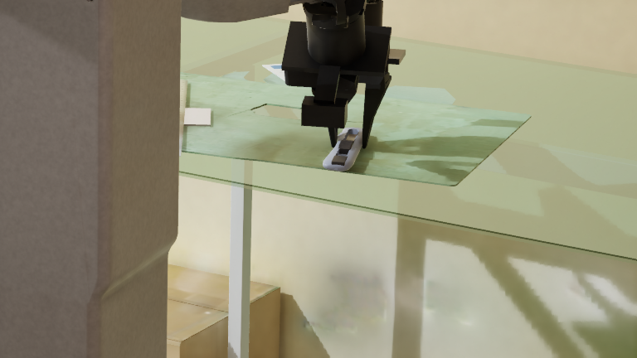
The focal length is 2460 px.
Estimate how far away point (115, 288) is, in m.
2.114
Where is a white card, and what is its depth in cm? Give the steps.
Position in the image: (192, 120)
Opposite edges: (184, 116), (210, 117)
Apparent size = √((210 − 184)² + (117 − 116)²) = 26 px
Real size ≈ 2.8 cm
Distance = focal length × real size / apparent size = 2460 × 2.8 / 26 = 264.9 cm
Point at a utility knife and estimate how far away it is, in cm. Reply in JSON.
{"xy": [337, 162], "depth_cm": 247.9}
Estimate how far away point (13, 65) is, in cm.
205.2
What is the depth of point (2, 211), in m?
2.093
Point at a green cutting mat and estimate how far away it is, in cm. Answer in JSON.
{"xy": [469, 135], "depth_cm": 263.0}
